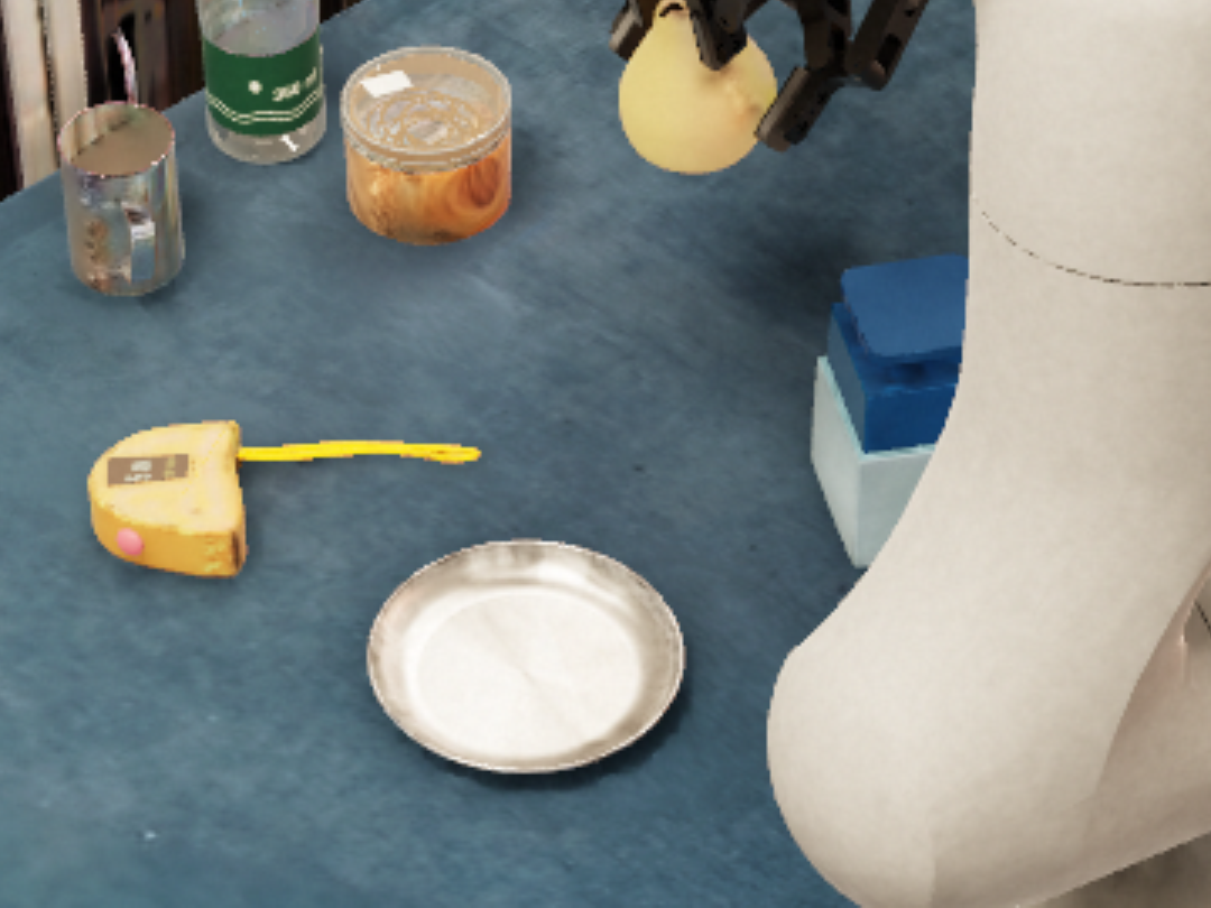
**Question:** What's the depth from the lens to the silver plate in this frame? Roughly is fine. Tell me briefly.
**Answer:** Measured from the camera, the silver plate is 6ft away.

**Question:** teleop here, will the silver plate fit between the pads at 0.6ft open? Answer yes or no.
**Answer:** yes

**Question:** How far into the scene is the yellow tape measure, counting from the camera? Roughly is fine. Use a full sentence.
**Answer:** Looking through the camera, the yellow tape measure is about 6ft away.

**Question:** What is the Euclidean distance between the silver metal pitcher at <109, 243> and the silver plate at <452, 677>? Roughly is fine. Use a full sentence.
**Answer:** Taking depth into account, the silver metal pitcher at <109, 243> and the silver plate at <452, 677> are 1ft apart.

